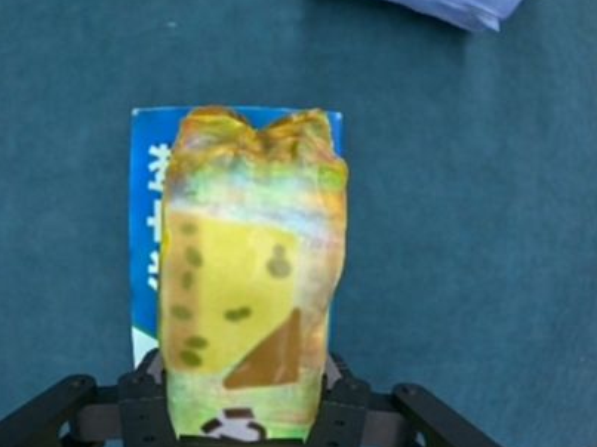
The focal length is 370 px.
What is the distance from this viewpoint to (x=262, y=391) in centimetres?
10.7

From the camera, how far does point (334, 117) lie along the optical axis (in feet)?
0.53

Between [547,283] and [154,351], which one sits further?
[547,283]

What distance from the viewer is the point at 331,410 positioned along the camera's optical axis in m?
0.08

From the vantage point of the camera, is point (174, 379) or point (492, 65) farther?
point (492, 65)

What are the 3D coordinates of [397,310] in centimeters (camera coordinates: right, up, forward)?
(6.4, -5.3, 22.4)

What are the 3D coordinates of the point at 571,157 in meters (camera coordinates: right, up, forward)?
(0.219, 0.058, 0.237)

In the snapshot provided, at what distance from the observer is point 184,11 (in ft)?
0.63

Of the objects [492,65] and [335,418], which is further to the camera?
[492,65]

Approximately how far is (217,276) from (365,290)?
0.439 feet

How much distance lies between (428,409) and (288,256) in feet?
0.20

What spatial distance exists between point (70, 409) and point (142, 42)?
0.661ft

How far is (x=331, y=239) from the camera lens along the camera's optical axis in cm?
10.9

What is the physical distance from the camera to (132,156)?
0.498 ft

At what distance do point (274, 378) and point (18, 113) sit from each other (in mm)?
224

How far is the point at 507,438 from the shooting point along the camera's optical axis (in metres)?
0.25

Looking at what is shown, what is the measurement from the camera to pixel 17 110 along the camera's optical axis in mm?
181
